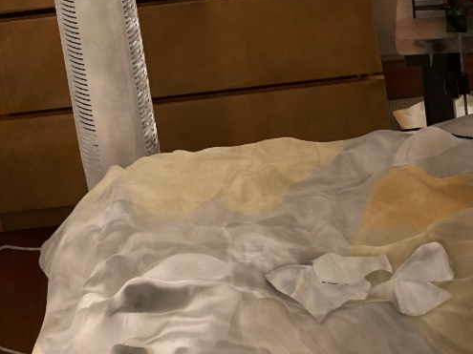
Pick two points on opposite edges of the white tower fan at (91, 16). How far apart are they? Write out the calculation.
Real size ≈ 13.6 cm
Edge pixels: (58, 22), (136, 9)
Apparent size = √((136 − 58)² + (22 − 9)²) = 79 px
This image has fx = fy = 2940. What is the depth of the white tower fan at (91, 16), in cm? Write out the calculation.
Distance = focal length × real size / apparent size = 2940 × 13.6 / 79 = 506.1 cm
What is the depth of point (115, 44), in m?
5.035
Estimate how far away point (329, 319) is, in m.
4.276
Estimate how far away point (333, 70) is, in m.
5.514
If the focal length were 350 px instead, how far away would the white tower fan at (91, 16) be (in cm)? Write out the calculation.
Distance = focal length × real size / apparent size = 350 × 13.6 / 79 = 60.3 cm
